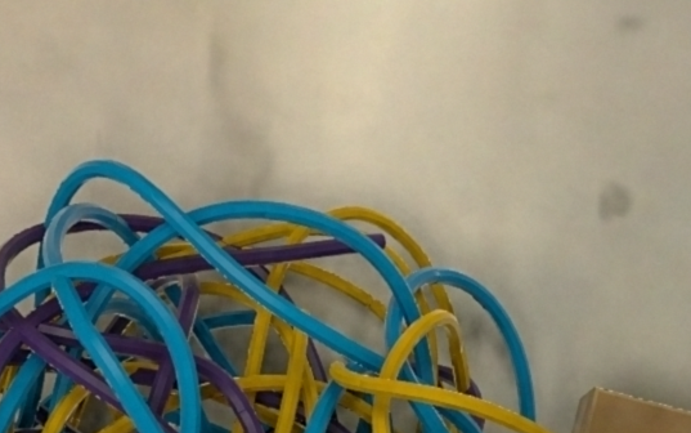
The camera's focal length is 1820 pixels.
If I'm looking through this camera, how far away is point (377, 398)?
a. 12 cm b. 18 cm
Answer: b
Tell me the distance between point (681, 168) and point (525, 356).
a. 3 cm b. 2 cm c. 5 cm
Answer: a
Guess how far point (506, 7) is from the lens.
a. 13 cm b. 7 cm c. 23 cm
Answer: c
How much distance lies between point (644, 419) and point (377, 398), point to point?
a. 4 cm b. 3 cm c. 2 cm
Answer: a
